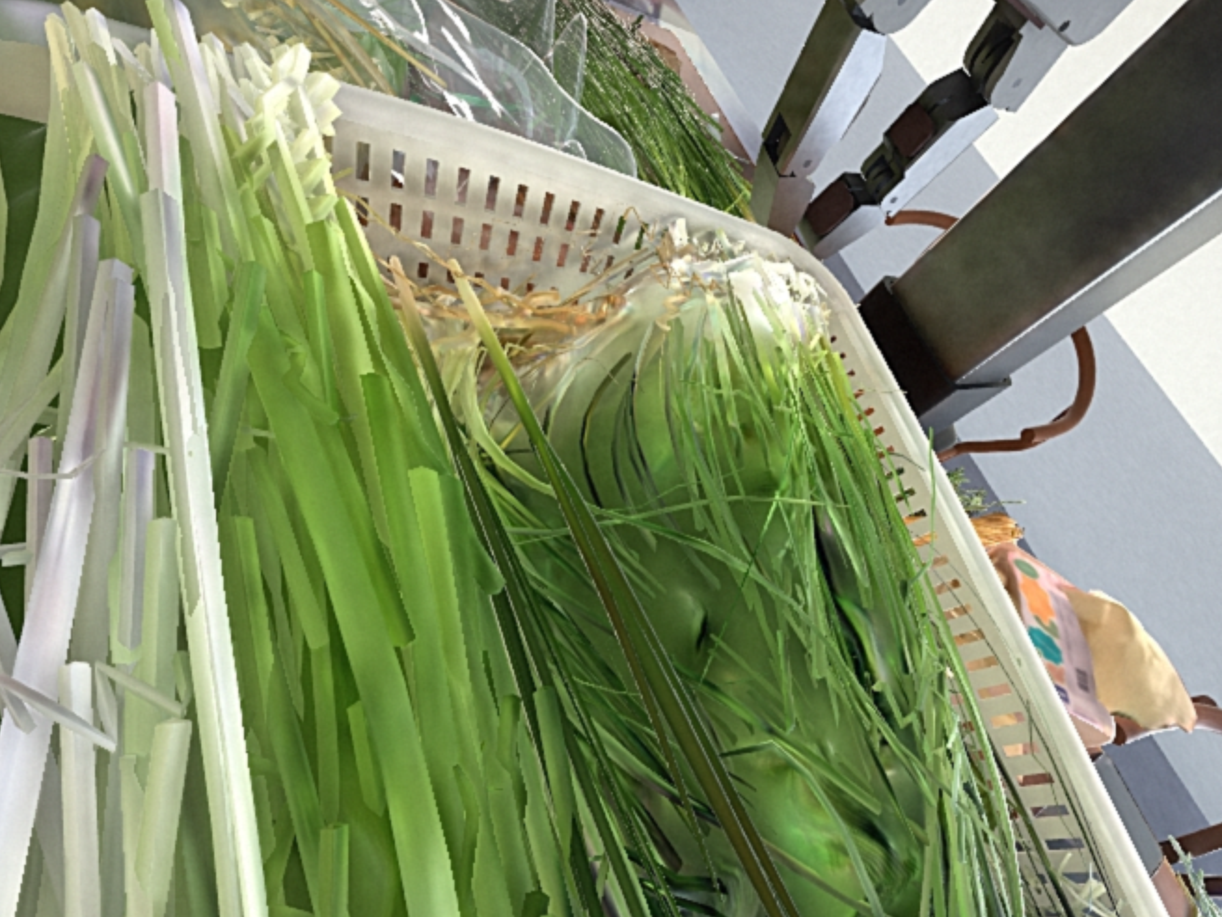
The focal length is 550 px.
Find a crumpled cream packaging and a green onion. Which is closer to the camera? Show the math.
Crumpled cream packaging: pixel (1155, 692), depth: about 33.5 cm
Green onion: pixel (677, 701), depth: about 15.0 cm
Comparison: 15.0 < 33.5
Answer: green onion
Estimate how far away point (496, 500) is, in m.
0.21
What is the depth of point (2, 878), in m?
0.07
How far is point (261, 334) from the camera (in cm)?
10.4
